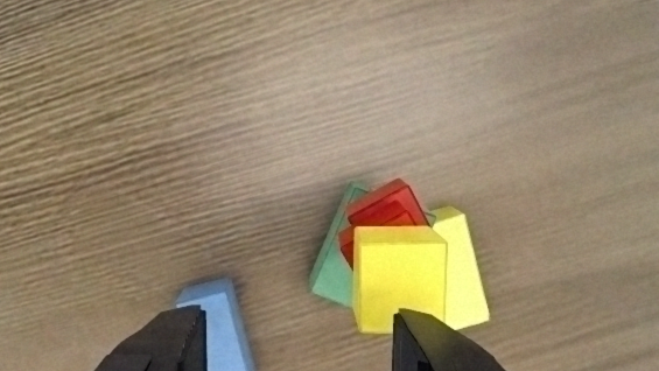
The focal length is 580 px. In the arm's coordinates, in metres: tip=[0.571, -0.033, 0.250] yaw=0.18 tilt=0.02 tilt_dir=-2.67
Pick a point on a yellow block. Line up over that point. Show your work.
Yellow block: at (391, 278)
Where the gripper would land: (296, 227)
Offset right in the picture ≈ 0.030 m
Offset up in the picture ≈ 0.012 m, ignoring height (the point only appears below the landing spot because of the viewpoint)
Picture right, in the arm's axes = (cos(yaw), sin(yaw)) = (cos(0.18), sin(0.18)) = (0.984, 0.179)
Picture up, in the arm's axes = (-sin(yaw), cos(yaw)) = (-0.179, 0.984)
Move = offset right * picture right + offset up * picture up = 0.030 * (0.984, 0.179) + 0.012 * (-0.179, 0.984) = (0.027, 0.017) m
Goal = tip + move = (0.571, -0.033) + (0.027, 0.017) = (0.598, -0.016) m
Length of the move = sqrt(0.027^2 + 0.017^2) = 0.032 m
Lined up before the move (within 0.02 m)? 0.032 >= 0.02, so no
